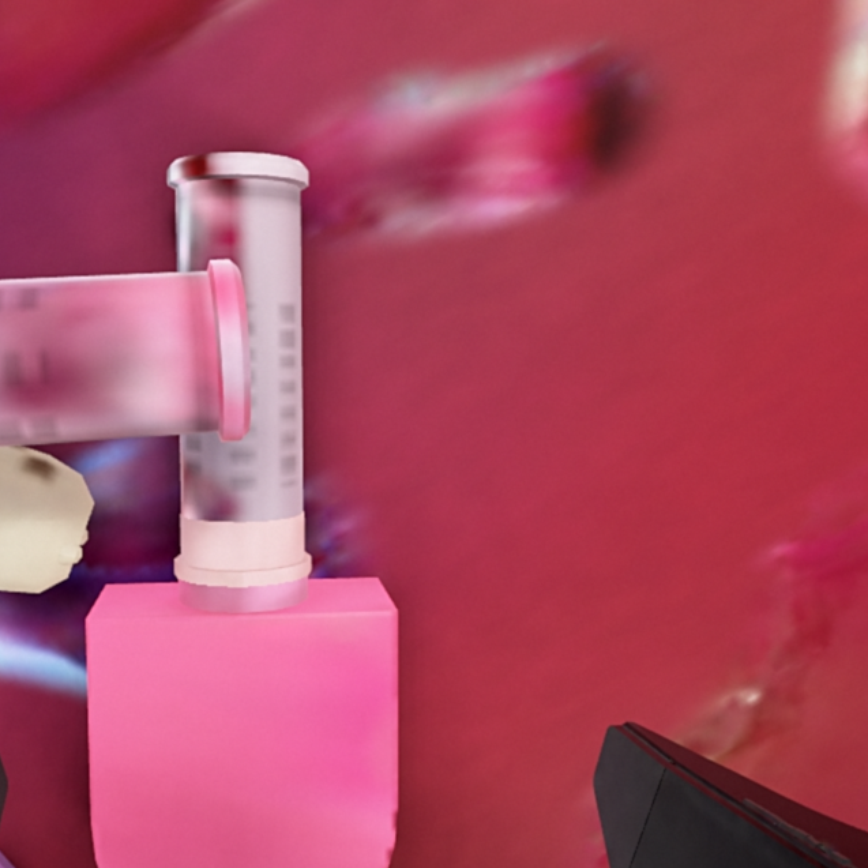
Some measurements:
Is the spot at column 78, row 617 leftwards compared to the claw?
yes
Is the spot at column 630, row 455 leftwards compared to the claw?
no
How far does the hand have to reach forward to get level with the spot at column 78, row 617, in cm? Just the number.
5.8
At what distance from the camera does the spot at column 630, row 455 appear, in cm? Just the number.
19.7
